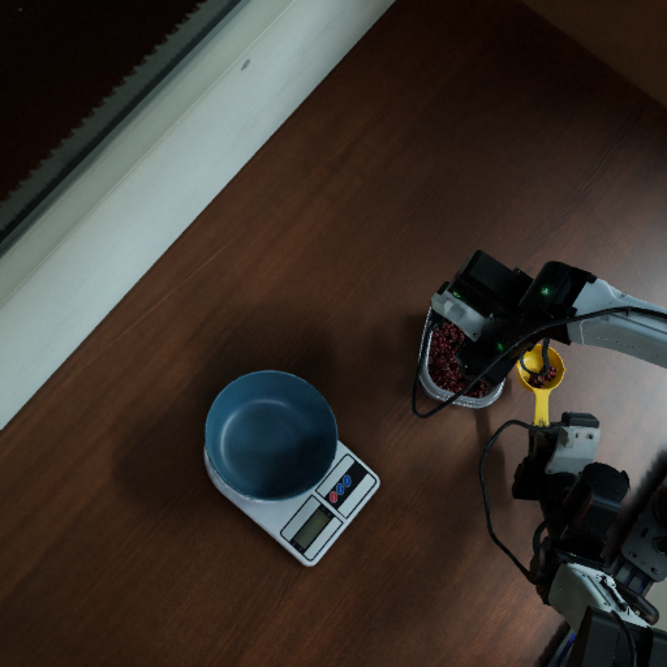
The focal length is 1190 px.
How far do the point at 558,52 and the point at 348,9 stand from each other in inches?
16.13

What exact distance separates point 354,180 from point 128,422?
48.6 cm

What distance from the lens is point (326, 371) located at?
1621mm

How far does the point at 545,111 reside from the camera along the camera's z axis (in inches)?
71.82

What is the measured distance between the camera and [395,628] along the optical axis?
1.521 meters

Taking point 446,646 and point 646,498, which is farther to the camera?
point 646,498

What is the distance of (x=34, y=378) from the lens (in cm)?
149.2

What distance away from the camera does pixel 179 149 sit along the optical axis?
1373 mm

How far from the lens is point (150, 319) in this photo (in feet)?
5.254

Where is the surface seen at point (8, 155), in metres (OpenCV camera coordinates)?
(-0.294, -0.161, 1.071)

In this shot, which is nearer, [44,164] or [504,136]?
[44,164]

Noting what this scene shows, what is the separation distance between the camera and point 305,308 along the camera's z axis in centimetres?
164.7

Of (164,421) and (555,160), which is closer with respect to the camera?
(164,421)

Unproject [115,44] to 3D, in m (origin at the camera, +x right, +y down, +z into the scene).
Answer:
(-0.205, -0.271, 1.114)

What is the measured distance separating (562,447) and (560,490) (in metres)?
0.053

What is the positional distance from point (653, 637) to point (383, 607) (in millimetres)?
454

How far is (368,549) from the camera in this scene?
1.549 metres
